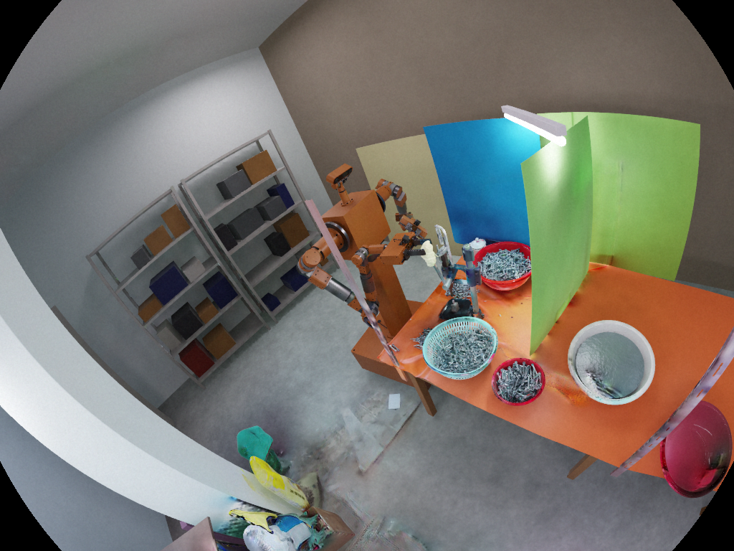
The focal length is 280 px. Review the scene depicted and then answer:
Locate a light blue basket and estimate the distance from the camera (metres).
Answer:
(469, 374), 0.910 metres

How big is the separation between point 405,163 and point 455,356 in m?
1.992

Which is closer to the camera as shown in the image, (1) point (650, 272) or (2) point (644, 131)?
(2) point (644, 131)

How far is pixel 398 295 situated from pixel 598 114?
141.3cm

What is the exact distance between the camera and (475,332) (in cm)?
111.5

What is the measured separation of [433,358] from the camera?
3.663 feet

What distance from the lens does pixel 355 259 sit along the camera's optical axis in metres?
1.169

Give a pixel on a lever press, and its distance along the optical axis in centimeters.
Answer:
[447, 278], 111.4 centimeters

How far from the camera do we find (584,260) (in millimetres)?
1027

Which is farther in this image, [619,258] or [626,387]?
[619,258]

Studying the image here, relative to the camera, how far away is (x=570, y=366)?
0.743m

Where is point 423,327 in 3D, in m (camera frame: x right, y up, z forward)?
(0.269, -0.246, 1.307)

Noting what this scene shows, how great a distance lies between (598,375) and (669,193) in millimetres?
826

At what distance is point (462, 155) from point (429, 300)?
771 mm

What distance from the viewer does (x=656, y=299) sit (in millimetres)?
800

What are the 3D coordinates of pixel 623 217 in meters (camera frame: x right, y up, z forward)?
(1.157, 0.263, 0.885)

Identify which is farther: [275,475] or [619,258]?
[275,475]

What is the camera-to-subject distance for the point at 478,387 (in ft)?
3.126

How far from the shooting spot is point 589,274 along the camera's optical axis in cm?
110.3
